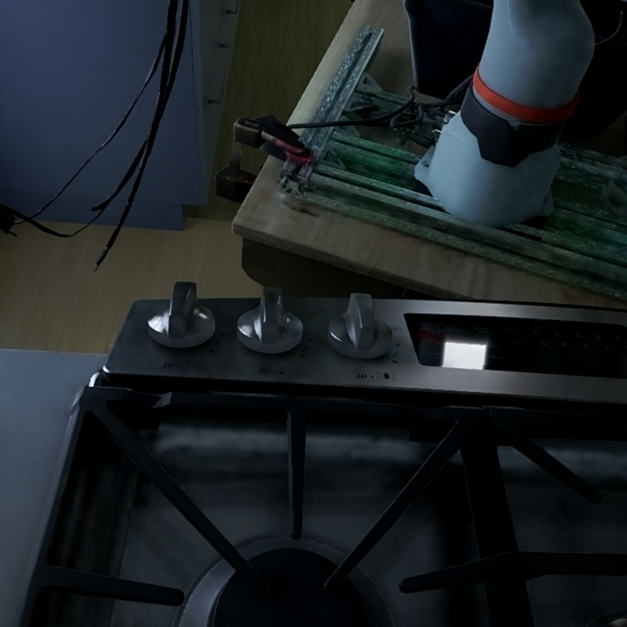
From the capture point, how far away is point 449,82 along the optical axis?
91.4cm

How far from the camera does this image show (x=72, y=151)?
1626 millimetres

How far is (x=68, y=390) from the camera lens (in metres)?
0.454

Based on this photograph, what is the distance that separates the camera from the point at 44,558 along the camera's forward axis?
1.098 feet

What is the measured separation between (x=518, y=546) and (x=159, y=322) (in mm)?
308

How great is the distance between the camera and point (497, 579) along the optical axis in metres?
0.358

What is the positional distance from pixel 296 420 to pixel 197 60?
4.085 feet

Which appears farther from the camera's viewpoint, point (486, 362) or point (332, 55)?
point (332, 55)

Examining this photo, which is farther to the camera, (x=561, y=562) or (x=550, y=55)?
(x=550, y=55)

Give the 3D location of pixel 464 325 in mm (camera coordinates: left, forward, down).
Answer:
(-133, 545, 10)

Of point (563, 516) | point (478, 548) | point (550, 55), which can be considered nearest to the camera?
point (478, 548)

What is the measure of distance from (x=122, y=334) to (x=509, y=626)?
1.078 ft

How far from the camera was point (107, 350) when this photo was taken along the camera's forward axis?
1.553 metres

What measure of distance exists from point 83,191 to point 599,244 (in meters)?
1.389

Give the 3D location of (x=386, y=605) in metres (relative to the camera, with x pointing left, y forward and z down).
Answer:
(-0.048, 0.409, 0.193)

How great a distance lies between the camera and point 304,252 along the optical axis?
79.6 centimetres

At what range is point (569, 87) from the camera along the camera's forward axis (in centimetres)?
65.6
